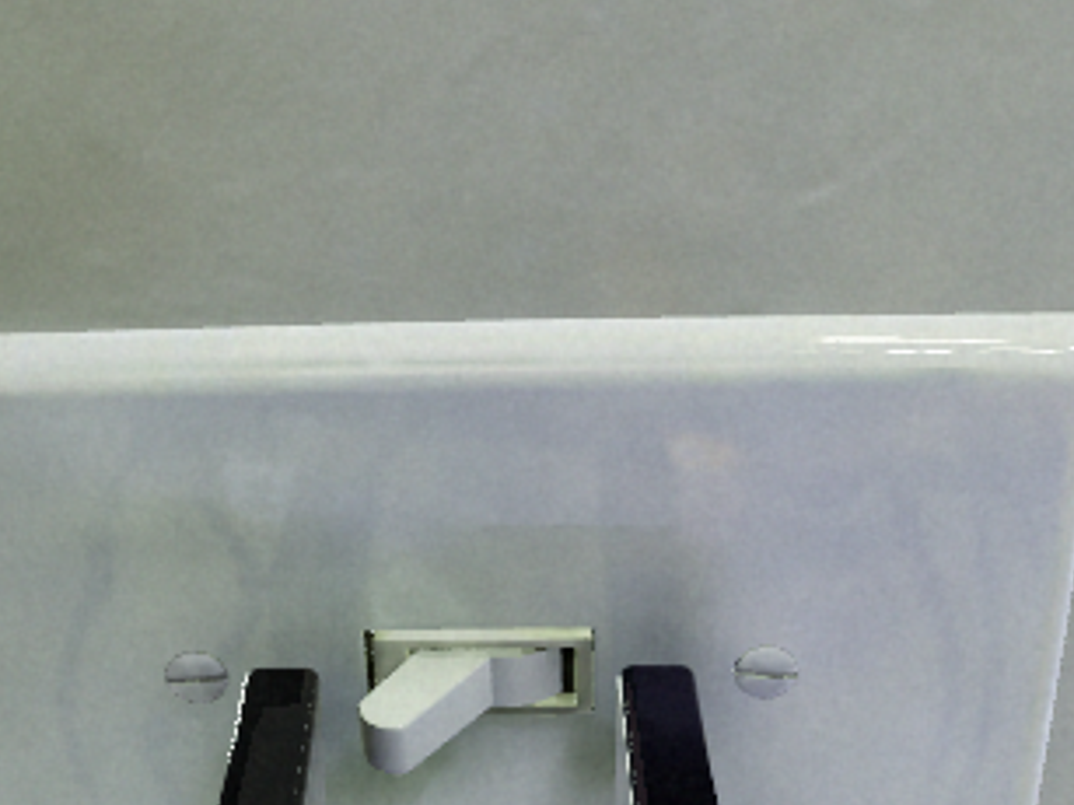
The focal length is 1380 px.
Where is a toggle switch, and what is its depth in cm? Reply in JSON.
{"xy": [425, 691], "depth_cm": 14.1}
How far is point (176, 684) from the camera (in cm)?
15.0
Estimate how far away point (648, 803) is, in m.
0.123
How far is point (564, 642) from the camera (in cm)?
14.6
